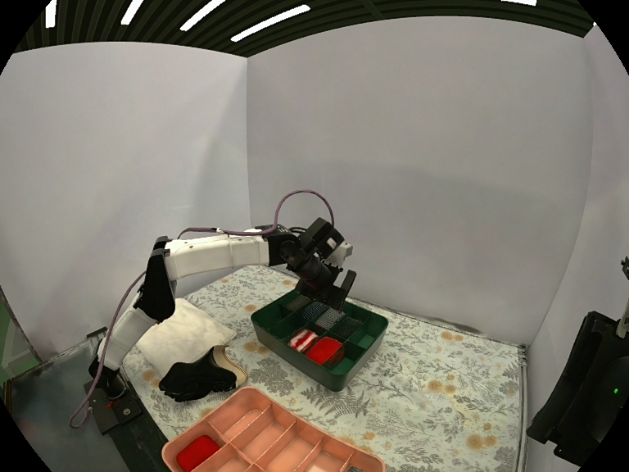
> depth check: point [290, 274] beyond the red rolled underwear at [319, 354]? Return a boolean.
true
> How far is the green divided box at [270, 329] from where the picture was taken? Use inches. Leave out the unit.
23.5
> please estimate depth for the black rolled socks at [350, 327]
Use inches. Leave out the unit.
23.9
> Estimate the distance between the camera and point [253, 370]. Use inches. Leave out the unit.
21.0
> Is point [329, 284] less than 51in from the camera? Return a boolean.
true
> Given 10in, is point [382, 368] nearer the camera than that? Return a boolean.
false
> please estimate depth for point [442, 357]
Use inches. Leave out the unit.
21.5
> Report the depth value at point [437, 366]. Use inches. Leave out the unit.
20.4
